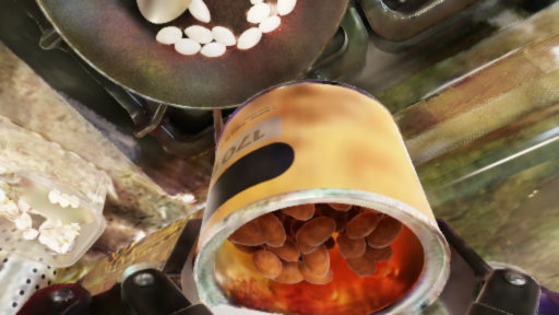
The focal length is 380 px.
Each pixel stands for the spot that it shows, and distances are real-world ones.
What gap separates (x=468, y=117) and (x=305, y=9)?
0.596ft

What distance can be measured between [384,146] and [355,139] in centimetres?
1.2

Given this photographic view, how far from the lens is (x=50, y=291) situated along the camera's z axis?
0.094 metres

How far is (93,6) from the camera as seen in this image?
0.872 ft

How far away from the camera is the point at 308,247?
0.467 ft

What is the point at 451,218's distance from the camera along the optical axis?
10.05 inches

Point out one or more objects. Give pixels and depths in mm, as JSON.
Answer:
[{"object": "almond", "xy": [361, 268], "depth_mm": 151}, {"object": "loose pumpkin seed", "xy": [256, 10], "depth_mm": 274}]

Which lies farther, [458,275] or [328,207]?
[328,207]

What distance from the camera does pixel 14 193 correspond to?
441 millimetres

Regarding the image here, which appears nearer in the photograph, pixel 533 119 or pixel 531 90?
pixel 533 119

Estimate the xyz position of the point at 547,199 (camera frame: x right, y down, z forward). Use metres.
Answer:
(0.172, 0.027, 0.246)

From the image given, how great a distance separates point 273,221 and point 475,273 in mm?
65

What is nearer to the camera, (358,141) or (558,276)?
(358,141)

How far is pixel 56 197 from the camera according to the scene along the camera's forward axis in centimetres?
43.7

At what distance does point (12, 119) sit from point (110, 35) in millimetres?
217

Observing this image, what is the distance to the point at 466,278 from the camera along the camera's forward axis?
0.111 metres

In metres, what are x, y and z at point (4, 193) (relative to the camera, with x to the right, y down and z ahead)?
(-0.307, 0.040, 0.428)

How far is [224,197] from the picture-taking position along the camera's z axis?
0.117 m
